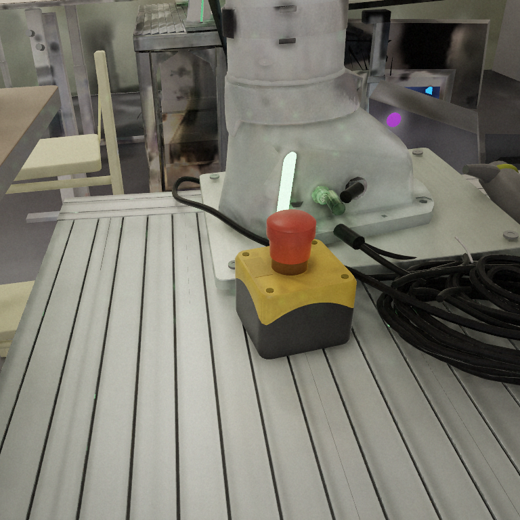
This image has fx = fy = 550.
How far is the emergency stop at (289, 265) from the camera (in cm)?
43.8
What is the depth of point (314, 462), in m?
0.350
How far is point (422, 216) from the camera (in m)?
0.543
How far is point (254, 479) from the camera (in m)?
0.342
